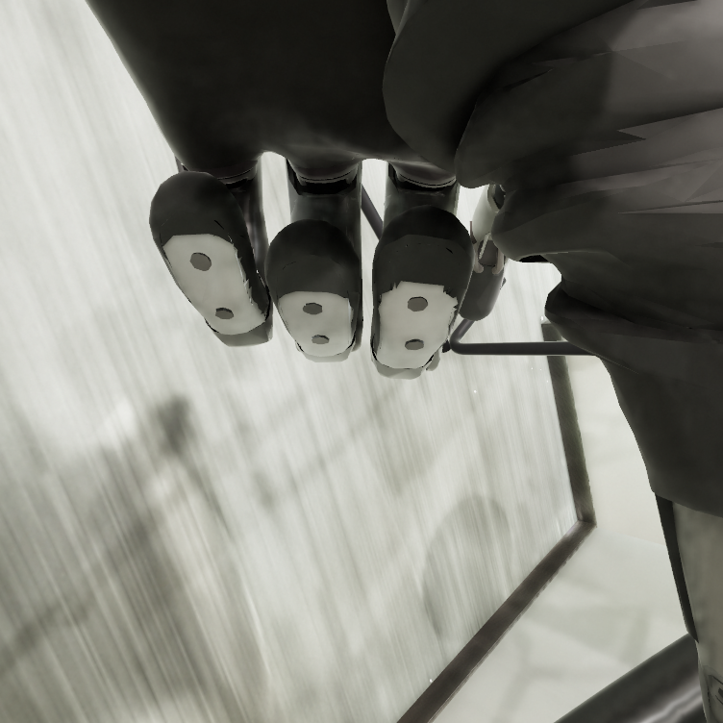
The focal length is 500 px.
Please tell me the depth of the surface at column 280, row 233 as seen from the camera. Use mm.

around 61 millimetres

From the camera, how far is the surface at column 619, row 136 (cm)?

around 2.9 centimetres

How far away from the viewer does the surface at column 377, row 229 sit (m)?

around 0.772 metres

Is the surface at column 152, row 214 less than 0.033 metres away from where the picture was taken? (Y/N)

N

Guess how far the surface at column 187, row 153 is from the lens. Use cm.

around 7.5 centimetres

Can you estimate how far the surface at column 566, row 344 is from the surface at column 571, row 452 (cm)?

around 63.1 centimetres

